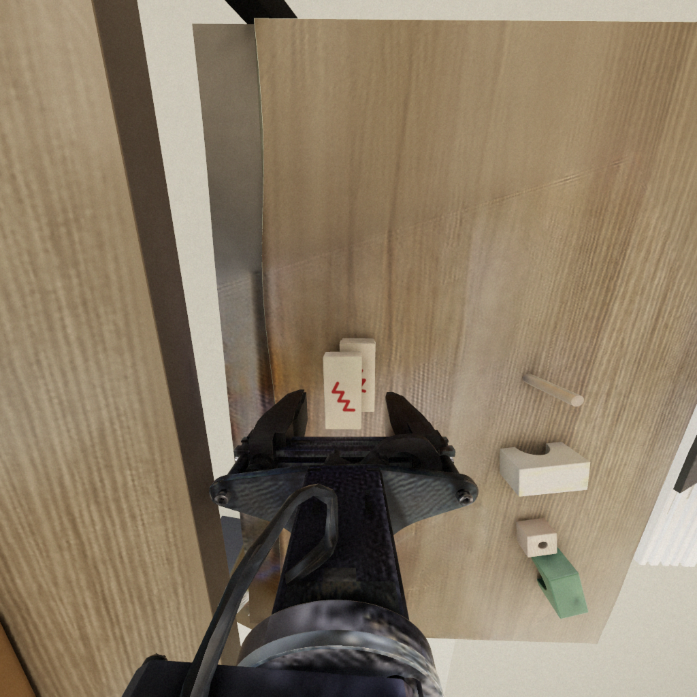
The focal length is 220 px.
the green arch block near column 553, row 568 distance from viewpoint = 23.3 cm
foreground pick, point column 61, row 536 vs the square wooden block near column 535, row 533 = point column 61, row 536
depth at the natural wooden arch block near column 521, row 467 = 20.0 cm
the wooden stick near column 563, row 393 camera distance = 16.9 cm
